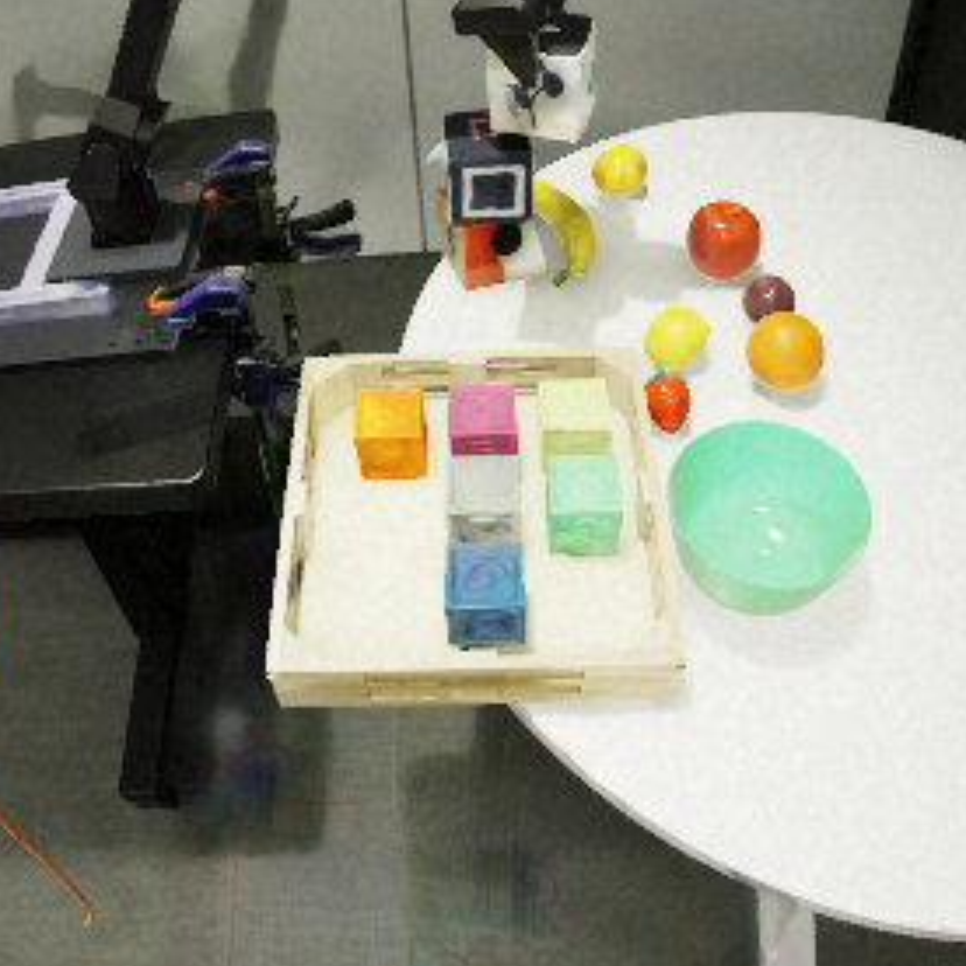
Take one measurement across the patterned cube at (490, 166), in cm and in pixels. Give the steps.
Physical span ≈ 7.9 cm
Opposite edges: (441, 170), (531, 163)
Span in the image = √((531 - 441)² + (170 - 163)²) = 90 px
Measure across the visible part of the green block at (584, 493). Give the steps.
Physical span ≈ 7.3 cm
Opposite edges: (584, 455), (584, 552)
Span in the image = 552 - 455 = 97 px
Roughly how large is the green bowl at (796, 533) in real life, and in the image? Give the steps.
Physical span ≈ 15.1 cm
Opposite edges: (668, 518), (870, 518)
Span in the image = 870 - 668 = 202 px
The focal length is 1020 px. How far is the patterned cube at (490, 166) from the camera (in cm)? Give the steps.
Depth = focal length · physical span / span in the image = 1020 · 7.9 / 90 = 89.5 cm
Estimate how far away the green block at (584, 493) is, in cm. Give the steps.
Depth = focal length · physical span / span in the image = 1020 · 7.3 / 97 = 76.8 cm
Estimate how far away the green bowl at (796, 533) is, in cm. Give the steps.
Depth = focal length · physical span / span in the image = 1020 · 15.1 / 202 = 76.2 cm
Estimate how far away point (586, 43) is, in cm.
73.1
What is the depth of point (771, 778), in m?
0.661
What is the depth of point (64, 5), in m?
1.631
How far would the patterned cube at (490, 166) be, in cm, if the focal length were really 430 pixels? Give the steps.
Depth = focal length · physical span / span in the image = 430 · 7.9 / 90 = 37.7 cm
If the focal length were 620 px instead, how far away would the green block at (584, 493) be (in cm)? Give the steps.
Depth = focal length · physical span / span in the image = 620 · 7.3 / 97 = 46.7 cm
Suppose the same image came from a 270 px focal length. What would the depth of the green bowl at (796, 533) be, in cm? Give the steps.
Depth = focal length · physical span / span in the image = 270 · 15.1 / 202 = 20.2 cm
